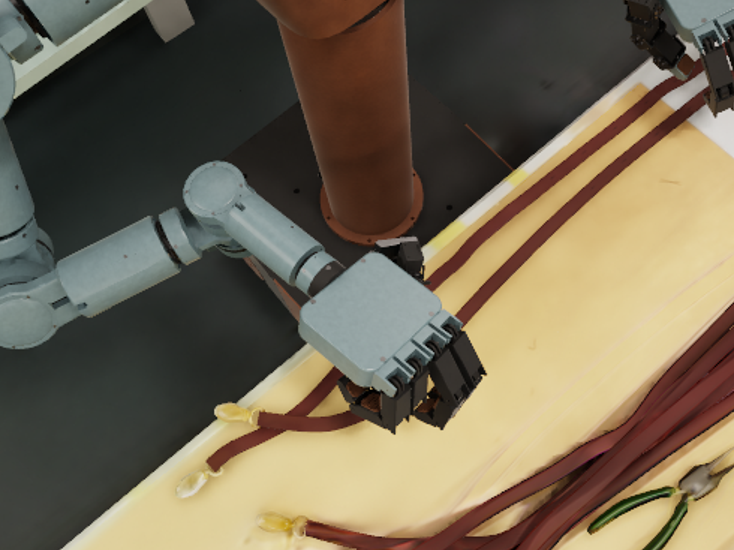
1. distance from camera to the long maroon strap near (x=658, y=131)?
93.2 cm
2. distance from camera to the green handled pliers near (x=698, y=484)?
78.4 cm
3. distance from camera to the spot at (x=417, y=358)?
67.2 cm
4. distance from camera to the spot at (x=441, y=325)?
69.5 cm
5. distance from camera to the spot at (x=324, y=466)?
82.9 cm
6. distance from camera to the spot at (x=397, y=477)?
82.0 cm
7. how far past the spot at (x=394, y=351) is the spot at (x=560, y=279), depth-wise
21.3 cm
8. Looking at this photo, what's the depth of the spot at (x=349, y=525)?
80.7 cm
